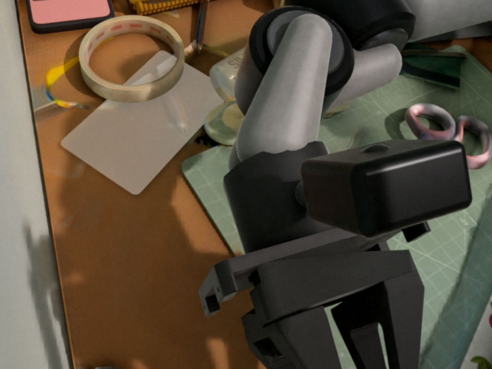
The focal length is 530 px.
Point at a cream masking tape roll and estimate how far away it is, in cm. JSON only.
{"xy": [114, 90], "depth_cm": 39.7}
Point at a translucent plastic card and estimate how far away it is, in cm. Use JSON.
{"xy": [145, 133], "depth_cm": 39.5}
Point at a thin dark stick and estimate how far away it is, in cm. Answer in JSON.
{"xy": [199, 38], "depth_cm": 45.4}
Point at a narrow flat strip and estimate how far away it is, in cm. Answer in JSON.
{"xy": [439, 53], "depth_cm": 48.8}
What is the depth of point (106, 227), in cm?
35.2
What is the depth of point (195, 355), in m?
0.31
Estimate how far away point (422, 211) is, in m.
0.16
